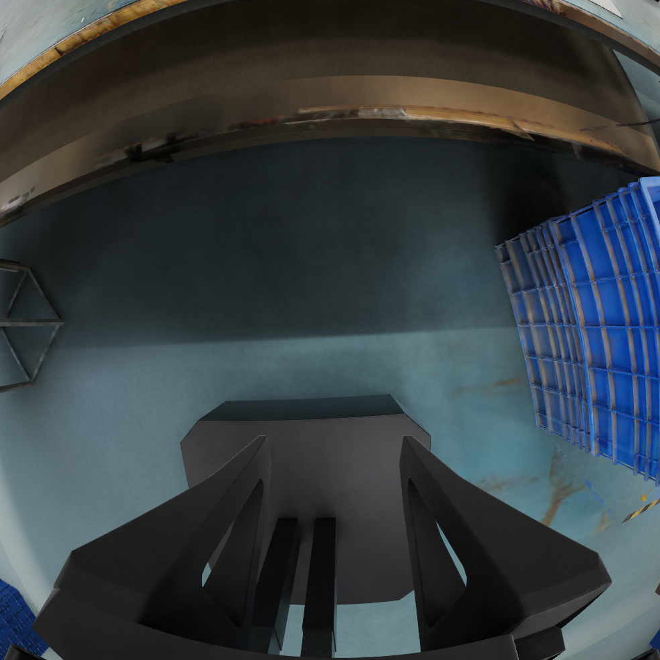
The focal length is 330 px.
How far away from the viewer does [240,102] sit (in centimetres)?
50.9

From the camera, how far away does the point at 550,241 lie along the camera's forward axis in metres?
0.658

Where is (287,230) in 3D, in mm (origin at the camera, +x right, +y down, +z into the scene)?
(-130, -301, 950)

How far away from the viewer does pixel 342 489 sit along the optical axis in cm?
70.5

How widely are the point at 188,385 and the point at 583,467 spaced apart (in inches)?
59.02

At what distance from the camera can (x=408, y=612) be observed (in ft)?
3.153

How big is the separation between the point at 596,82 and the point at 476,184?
541 mm

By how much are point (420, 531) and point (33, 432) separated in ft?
5.574

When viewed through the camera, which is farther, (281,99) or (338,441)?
(338,441)

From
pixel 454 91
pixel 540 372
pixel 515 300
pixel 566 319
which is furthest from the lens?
pixel 515 300

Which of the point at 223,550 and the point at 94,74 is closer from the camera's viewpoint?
the point at 223,550

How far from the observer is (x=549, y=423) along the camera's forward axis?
0.852m

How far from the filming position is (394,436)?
2.296ft

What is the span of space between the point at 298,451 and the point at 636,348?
2.582 ft

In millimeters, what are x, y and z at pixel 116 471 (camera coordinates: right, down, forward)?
(-822, 540, 980)

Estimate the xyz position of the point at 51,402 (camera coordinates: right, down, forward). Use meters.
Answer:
(-1.162, 0.295, 0.984)

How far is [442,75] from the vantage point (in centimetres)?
49.8

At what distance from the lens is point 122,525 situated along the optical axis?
45 millimetres

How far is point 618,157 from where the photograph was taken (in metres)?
0.487

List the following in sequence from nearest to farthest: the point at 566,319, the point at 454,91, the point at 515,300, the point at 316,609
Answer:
the point at 316,609 → the point at 454,91 → the point at 566,319 → the point at 515,300

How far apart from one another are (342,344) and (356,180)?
1.672 feet

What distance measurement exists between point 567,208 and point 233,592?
134.8 centimetres
